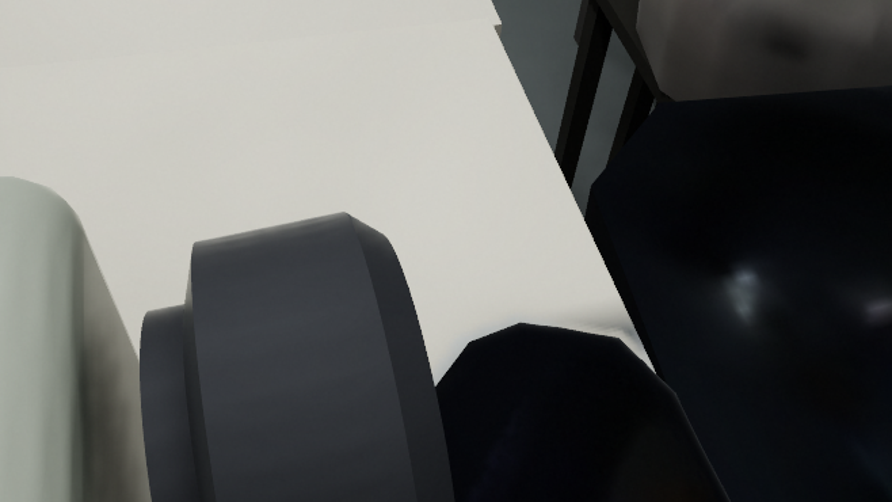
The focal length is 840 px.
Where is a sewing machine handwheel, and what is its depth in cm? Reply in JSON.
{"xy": [324, 449], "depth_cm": 11.1}
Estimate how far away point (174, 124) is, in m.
0.427
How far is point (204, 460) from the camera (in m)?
0.111
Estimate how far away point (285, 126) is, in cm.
43.5
